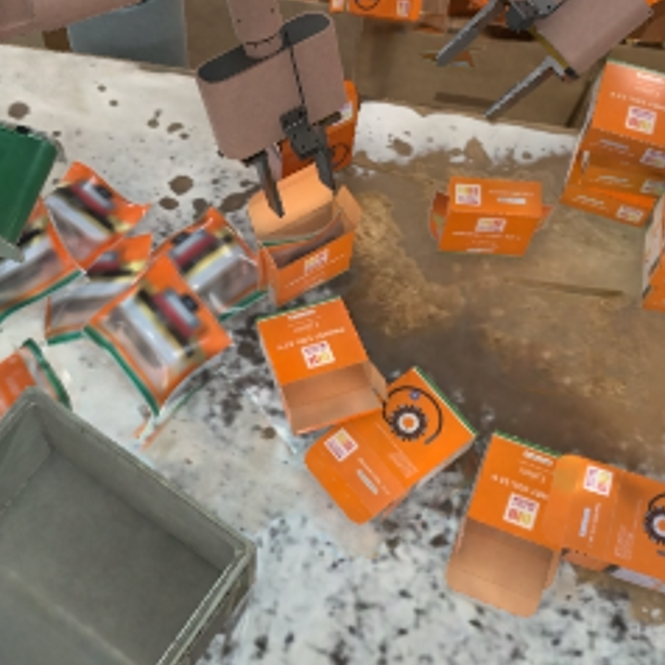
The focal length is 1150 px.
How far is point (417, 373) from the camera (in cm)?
130.9
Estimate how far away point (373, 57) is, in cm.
223.4
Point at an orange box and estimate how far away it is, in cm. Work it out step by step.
Pixel: (305, 361)
Endpoints: (303, 304), (342, 421)
Size in the image = √((342 − 303)² + (421 − 304)²) = 123 px
Actual size ≈ 14.9 cm
Distance = focal length × actual size ÷ size in the image = 1150 × 14.9 ÷ 123 = 139.3 cm
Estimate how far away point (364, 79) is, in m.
2.300
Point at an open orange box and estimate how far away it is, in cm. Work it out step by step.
Pixel: (507, 512)
Endpoints: (489, 603), (541, 447)
Size in the image = √((541 − 489)² + (603 − 447)²) = 164 px
Actual size ≈ 17.8 cm
Distance = focal length × actual size ÷ size in the image = 1150 × 17.8 ÷ 164 = 124.8 cm
